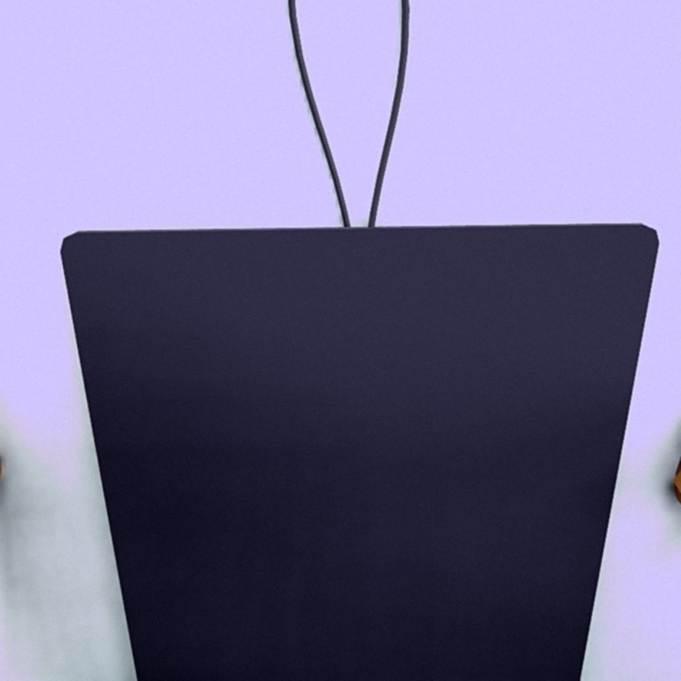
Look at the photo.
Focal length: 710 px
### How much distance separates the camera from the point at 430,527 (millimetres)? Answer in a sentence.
By my estimate, the point at 430,527 is 69 millimetres from the camera.

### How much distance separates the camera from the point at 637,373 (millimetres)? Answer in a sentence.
By my estimate, the point at 637,373 is 64 millimetres from the camera.

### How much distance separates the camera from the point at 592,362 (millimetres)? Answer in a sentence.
By my estimate, the point at 592,362 is 61 millimetres from the camera.

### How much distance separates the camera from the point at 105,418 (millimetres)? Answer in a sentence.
By my estimate, the point at 105,418 is 63 millimetres from the camera.

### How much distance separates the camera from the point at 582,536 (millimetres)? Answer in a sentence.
By my estimate, the point at 582,536 is 69 millimetres from the camera.

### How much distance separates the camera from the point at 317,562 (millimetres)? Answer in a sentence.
By my estimate, the point at 317,562 is 70 millimetres from the camera.

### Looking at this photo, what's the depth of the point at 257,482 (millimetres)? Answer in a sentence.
The estimated depth of the point at 257,482 from the camera is 66 millimetres.

